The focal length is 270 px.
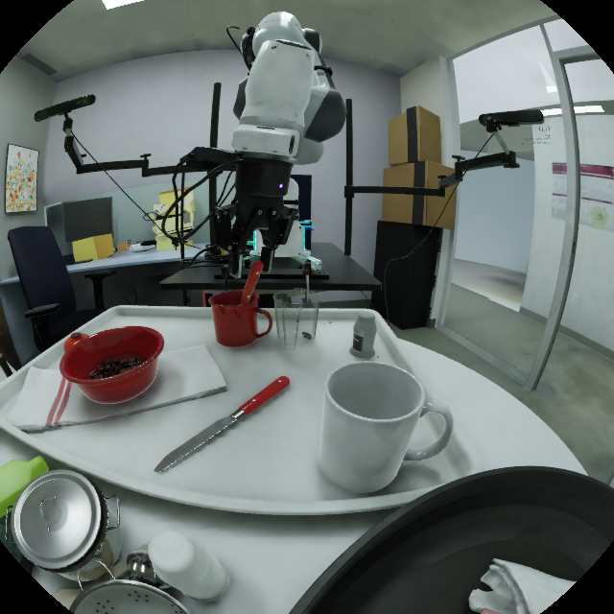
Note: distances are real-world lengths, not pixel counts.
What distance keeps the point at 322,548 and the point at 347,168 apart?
1.130m

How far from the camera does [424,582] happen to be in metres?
0.102

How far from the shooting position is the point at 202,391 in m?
0.315

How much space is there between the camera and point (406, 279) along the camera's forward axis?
214.3 cm

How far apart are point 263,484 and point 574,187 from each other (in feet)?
6.351

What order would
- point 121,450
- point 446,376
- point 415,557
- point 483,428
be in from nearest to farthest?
point 415,557
point 121,450
point 483,428
point 446,376

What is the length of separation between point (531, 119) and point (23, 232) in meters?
2.100

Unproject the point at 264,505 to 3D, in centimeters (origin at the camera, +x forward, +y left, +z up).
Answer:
(15.8, 3.2, -14.8)

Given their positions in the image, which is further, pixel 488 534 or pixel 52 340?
pixel 52 340

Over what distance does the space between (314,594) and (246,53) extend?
85.1 cm

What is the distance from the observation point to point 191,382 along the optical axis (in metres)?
0.335

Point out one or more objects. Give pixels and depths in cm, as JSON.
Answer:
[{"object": "white mug", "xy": [354, 407], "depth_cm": 25.0}, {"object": "red handled utensil", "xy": [253, 277], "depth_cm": 38.9}, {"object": "red mug", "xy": [224, 308], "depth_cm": 41.6}, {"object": "small white bottle", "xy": [205, 580], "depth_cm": 8.5}, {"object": "office chair", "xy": [50, 307], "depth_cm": 83.6}]

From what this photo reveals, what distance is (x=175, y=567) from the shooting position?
0.077 m

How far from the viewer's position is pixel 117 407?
26.2 centimetres

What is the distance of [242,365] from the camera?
15.56 inches

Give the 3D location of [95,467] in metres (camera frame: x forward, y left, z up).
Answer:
(0.154, 0.191, -0.145)

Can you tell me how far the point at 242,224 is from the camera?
0.343 metres

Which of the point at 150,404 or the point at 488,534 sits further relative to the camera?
the point at 150,404
